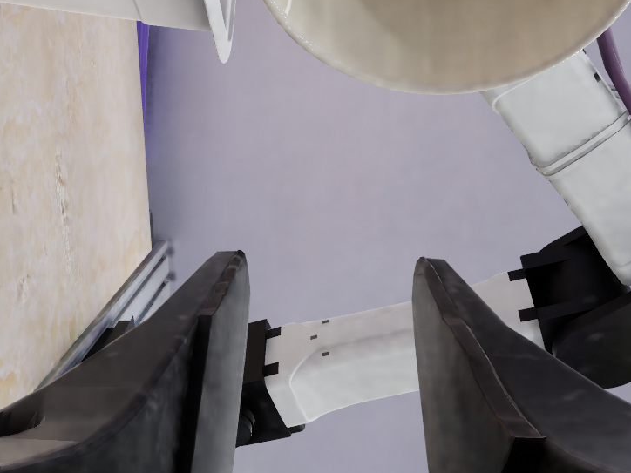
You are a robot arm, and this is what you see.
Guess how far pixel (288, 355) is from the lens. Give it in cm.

56.9 centimetres

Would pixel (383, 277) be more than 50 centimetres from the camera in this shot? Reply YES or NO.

YES

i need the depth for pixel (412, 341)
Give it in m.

0.545 metres

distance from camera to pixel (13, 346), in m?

0.498 metres

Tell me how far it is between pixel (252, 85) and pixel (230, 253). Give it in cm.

74.4 centimetres

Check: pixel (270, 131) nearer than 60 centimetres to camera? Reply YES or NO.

NO

